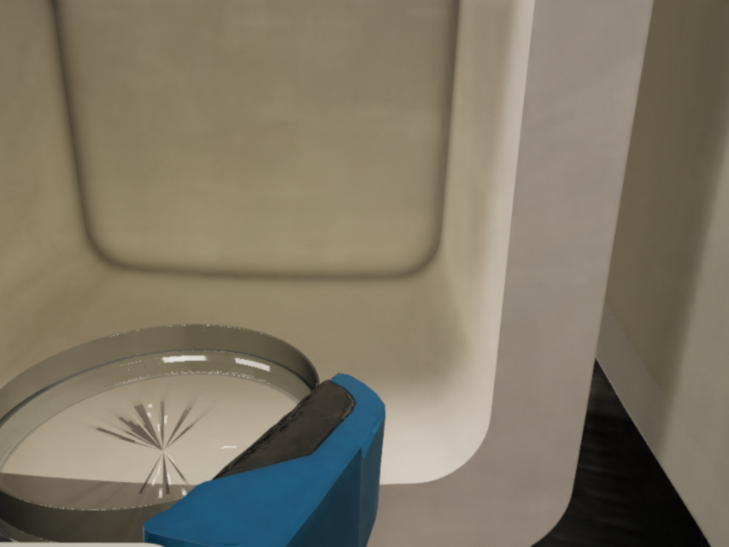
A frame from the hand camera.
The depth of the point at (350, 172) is 36.8 cm.
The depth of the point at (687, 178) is 20.2 cm.
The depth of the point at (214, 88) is 35.4 cm.
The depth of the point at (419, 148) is 36.3 cm.
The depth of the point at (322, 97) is 35.5 cm.
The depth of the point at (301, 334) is 32.1 cm.
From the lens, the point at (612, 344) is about 26.6 cm away.
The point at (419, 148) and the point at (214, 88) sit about 11.3 cm from each other.
